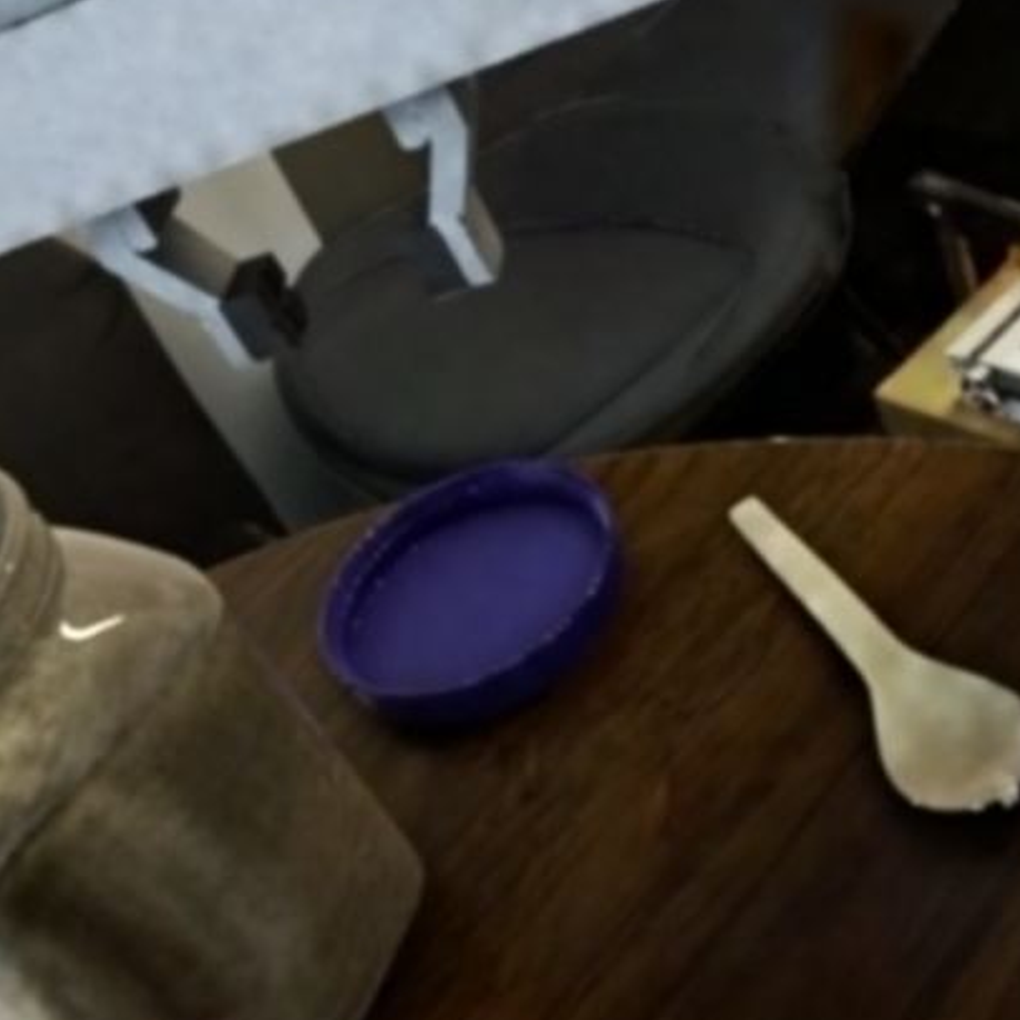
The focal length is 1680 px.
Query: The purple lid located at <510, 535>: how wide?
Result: In reality, the purple lid located at <510, 535> is 0.094 m wide.
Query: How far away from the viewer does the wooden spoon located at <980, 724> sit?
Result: The camera sees the wooden spoon located at <980, 724> at a depth of 0.413 m.
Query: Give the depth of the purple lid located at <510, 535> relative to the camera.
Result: The camera depth at the purple lid located at <510, 535> is 0.526 m.
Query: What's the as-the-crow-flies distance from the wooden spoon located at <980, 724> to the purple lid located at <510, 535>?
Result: The purple lid located at <510, 535> lies at a distance from the wooden spoon located at <980, 724> of about 0.180 m.
